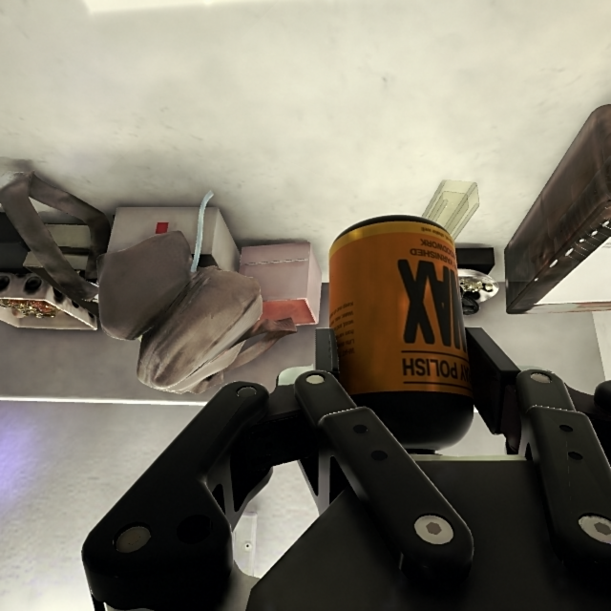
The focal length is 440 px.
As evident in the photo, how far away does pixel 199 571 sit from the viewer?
0.07 metres

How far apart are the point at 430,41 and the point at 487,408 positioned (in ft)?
0.67

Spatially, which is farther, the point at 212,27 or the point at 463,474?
the point at 212,27

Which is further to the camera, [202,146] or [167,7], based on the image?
[202,146]

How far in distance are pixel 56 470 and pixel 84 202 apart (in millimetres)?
335

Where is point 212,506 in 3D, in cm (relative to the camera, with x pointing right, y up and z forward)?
(-1.7, -3.6, 7.9)

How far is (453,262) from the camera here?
162mm

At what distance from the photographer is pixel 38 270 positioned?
0.44m

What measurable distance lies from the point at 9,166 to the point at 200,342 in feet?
0.71

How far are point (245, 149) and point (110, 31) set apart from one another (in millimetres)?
112

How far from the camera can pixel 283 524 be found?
48.9 centimetres

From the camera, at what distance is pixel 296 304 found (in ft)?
1.70

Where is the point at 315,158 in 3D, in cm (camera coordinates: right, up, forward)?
(0.8, 11.2, 33.7)

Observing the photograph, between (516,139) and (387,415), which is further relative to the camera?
(516,139)

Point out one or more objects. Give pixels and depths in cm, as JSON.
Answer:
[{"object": "gray cloth bag", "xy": [160, 270], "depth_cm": 34.6}, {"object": "dark brown box", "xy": [592, 167], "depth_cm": 27.1}]

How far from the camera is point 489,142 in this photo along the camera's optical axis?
1.031 feet

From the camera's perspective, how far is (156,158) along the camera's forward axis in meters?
0.34

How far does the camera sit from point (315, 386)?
11.7 centimetres
